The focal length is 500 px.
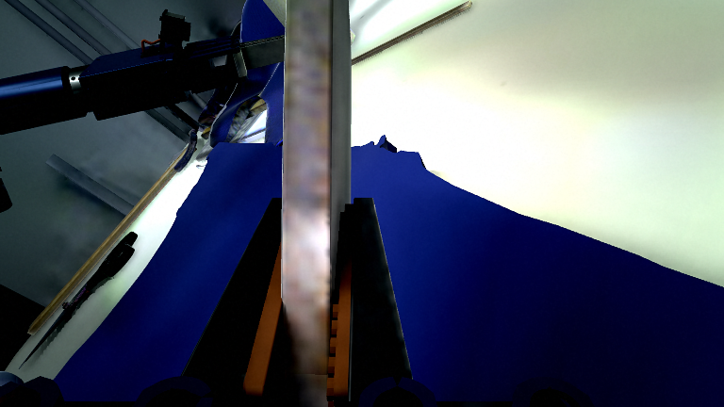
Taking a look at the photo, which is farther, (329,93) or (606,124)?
(606,124)

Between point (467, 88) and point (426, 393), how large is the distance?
0.398 m

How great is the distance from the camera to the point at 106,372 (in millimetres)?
561

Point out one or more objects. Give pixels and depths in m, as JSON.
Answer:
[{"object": "thin brown stick", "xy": [468, 5], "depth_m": 0.523}, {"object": "black scissors", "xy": [110, 268], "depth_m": 0.786}]

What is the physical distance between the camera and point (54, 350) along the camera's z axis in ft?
2.509

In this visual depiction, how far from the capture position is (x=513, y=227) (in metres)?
0.268

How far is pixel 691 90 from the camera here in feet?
0.887

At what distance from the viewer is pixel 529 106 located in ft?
1.167

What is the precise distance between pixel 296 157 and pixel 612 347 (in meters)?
0.176

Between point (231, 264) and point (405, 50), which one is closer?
point (231, 264)

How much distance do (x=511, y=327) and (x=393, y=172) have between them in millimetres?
166

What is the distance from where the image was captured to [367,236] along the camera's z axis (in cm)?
9.9

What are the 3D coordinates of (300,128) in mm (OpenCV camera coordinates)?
(-11, -13, 85)

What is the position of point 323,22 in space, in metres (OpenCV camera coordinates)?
(-0.007, -0.032, 0.087)

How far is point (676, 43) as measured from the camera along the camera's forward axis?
0.981 feet

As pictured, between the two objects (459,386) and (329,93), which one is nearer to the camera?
(329,93)

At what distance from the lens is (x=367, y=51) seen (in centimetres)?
65.9

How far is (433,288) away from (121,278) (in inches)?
24.89
